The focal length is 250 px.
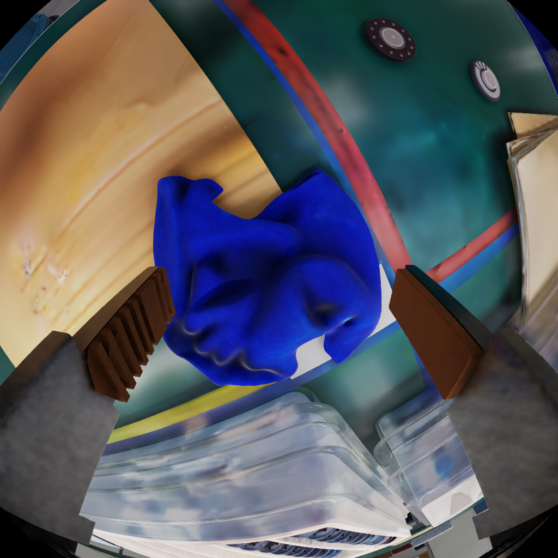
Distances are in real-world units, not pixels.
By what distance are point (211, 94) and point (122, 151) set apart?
6.5 cm

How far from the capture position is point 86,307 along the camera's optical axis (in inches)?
5.80

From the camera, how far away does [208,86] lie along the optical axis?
0.376 feet

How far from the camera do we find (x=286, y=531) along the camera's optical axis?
85 millimetres

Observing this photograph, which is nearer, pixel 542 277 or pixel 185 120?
pixel 185 120

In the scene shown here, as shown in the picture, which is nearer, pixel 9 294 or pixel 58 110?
pixel 58 110

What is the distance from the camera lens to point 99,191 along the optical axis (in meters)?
0.125

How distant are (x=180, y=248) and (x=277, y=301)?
0.060 meters

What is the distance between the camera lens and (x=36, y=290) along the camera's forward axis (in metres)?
0.138

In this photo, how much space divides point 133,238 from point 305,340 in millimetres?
120

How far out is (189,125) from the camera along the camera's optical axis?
12.2 centimetres

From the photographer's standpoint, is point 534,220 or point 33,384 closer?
point 33,384

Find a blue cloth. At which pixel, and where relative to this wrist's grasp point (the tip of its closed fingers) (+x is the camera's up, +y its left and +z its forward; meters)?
[327,269], offset (0.007, -0.021, 0.038)

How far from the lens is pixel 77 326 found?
151mm

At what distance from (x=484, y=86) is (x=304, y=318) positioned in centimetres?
25.2

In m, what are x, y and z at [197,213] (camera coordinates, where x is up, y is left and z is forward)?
(0.033, 0.041, 0.117)

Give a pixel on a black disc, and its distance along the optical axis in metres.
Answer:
(388, 31), 0.100 metres

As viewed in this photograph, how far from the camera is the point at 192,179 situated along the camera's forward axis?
0.132m

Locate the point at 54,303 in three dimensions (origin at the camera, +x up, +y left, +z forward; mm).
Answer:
(-20, 184, 143)
